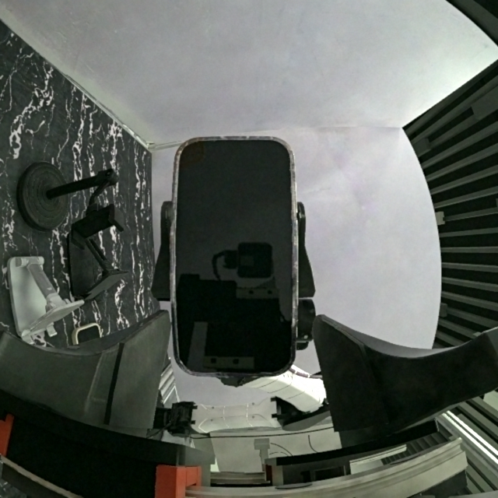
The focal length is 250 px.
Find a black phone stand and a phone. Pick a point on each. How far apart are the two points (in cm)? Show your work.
Black phone stand: pixel (92, 289), depth ≈ 35.8 cm
Phone: pixel (254, 267), depth ≈ 14.7 cm
Offset across the image ≈ 26.8 cm
Depth offset = 35.8 − 14.7 = 21.1 cm
Straight-line distance = √(offset across the image² + depth offset²) = √(26.8² + 21.1²) = 34.1 cm
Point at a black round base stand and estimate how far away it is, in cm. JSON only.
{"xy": [50, 205], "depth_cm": 30.4}
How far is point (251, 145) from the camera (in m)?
0.15
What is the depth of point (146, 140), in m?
0.77
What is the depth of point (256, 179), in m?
0.15
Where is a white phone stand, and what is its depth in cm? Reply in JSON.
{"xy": [33, 310], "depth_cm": 25.9}
